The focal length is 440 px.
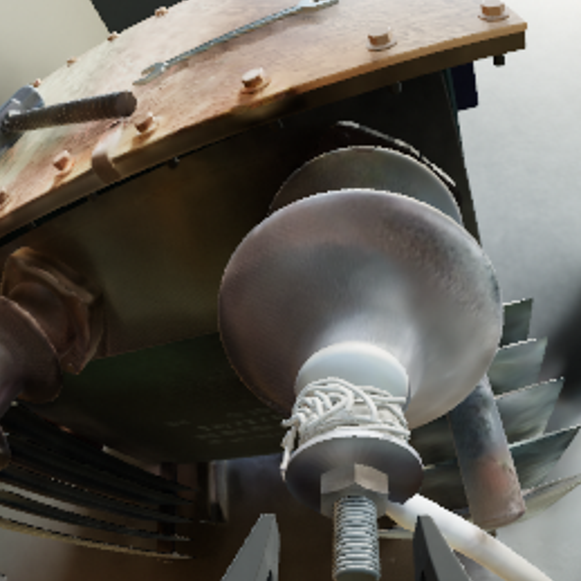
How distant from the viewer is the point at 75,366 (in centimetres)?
47.8

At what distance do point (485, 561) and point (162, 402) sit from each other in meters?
0.74

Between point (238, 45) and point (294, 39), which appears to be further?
point (238, 45)

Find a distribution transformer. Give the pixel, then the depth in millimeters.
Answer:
(229, 229), 395 millimeters

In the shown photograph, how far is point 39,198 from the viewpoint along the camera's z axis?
1.137 ft

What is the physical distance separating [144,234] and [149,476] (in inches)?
31.07

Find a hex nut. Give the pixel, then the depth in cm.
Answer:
(353,485), 11.1 cm

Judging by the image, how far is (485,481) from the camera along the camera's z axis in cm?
33.6

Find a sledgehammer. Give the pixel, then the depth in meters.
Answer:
[41,115], 0.399 meters

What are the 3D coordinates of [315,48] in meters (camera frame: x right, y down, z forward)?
(0.015, -0.182, 0.300)

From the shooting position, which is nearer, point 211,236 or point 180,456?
point 211,236

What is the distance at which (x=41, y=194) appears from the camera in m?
0.34

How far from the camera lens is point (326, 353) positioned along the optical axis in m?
0.15

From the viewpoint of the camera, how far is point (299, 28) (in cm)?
33.4

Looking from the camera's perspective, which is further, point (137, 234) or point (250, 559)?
point (137, 234)

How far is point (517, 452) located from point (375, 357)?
12.36 inches

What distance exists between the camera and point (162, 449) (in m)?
1.08

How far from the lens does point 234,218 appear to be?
389 mm

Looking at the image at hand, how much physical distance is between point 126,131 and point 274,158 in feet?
0.42

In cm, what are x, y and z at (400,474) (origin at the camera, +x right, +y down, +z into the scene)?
(3.1, 5.5, 12.2)
